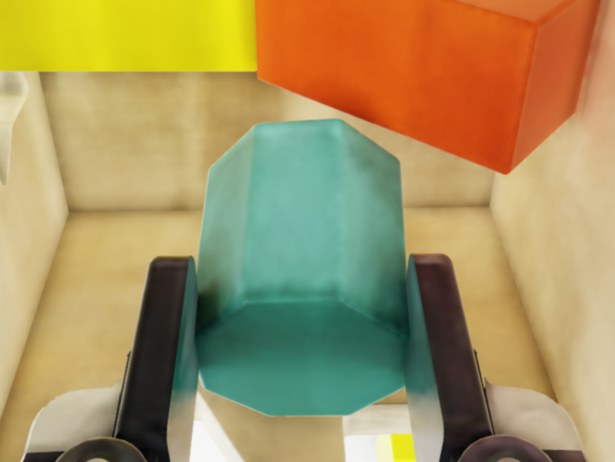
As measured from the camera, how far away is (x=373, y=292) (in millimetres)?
131

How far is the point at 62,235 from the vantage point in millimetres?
223

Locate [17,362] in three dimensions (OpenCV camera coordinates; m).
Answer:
(-0.066, 0.030, 0.185)

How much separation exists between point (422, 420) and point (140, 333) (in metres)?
0.043

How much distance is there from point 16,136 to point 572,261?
12.6 cm

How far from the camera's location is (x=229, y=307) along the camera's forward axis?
0.422ft

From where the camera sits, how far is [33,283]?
19.8cm

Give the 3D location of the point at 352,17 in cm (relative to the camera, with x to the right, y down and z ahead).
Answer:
(0.8, -3.9, 15.1)

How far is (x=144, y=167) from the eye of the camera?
0.223 m

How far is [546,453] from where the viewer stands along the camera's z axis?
0.106 meters

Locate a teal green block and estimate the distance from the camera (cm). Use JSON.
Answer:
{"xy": [277, 348], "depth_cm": 13.6}

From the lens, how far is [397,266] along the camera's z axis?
0.457 ft

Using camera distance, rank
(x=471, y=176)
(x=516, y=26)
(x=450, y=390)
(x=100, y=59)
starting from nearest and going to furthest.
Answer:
(x=450, y=390), (x=516, y=26), (x=100, y=59), (x=471, y=176)

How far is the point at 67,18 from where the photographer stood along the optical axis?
16.6 cm

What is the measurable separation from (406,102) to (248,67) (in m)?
0.039

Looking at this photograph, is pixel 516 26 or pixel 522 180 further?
pixel 522 180

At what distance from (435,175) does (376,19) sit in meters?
0.086

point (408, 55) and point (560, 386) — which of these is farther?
point (560, 386)
